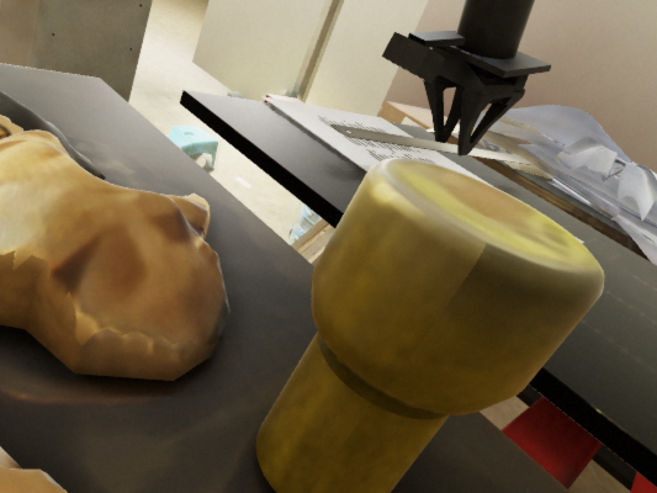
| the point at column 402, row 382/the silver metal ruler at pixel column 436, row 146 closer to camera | The point at column 402, row 382 |
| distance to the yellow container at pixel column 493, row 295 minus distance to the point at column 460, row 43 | -13.5 inches |
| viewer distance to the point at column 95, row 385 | 6.7 inches |
